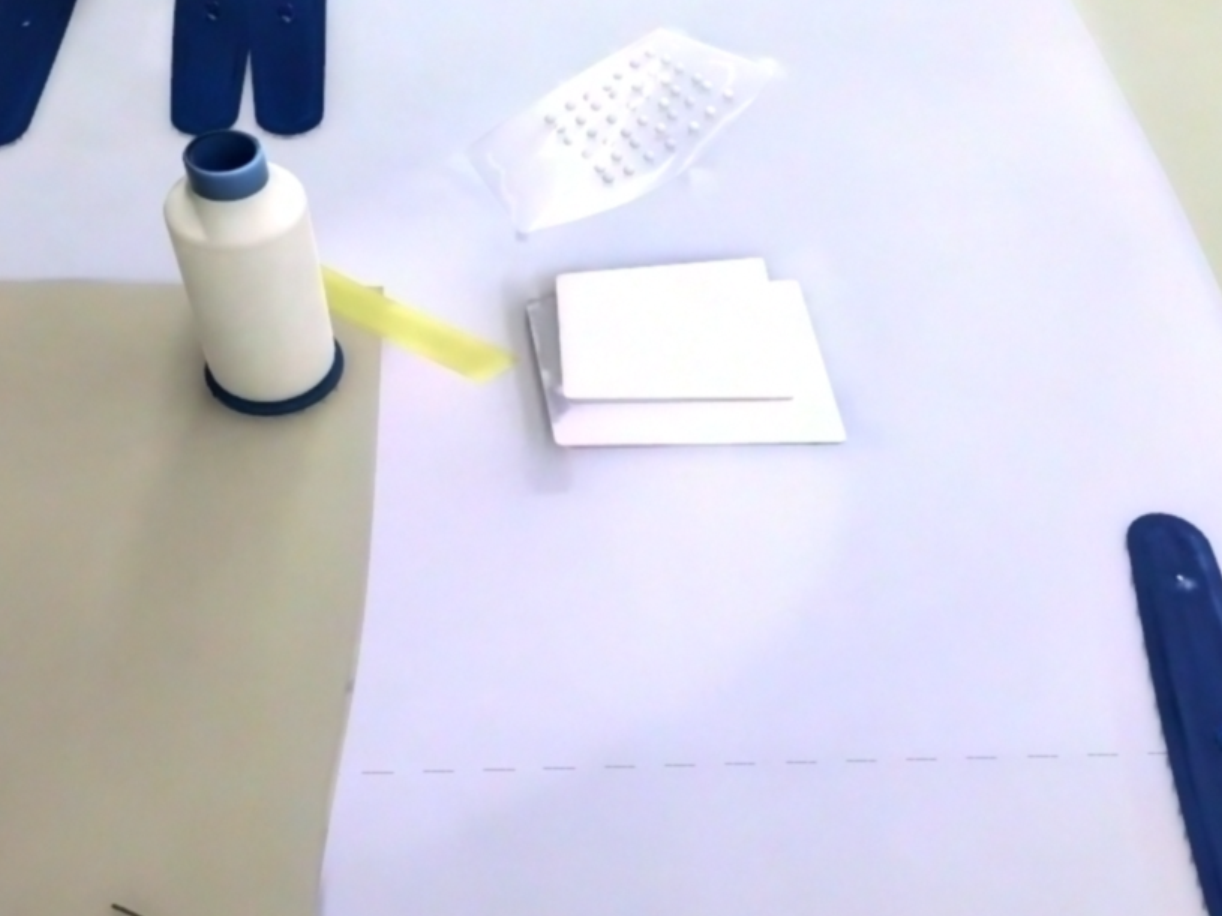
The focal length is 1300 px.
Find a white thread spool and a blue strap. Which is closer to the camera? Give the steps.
White thread spool: pixel (251, 212), depth ≈ 47.8 cm
Blue strap: pixel (32, 17), depth ≈ 71.8 cm
Compare the depths: 47.8 < 71.8
Closer: white thread spool
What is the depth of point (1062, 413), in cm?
58.3
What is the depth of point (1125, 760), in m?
0.470
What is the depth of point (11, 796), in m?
0.428
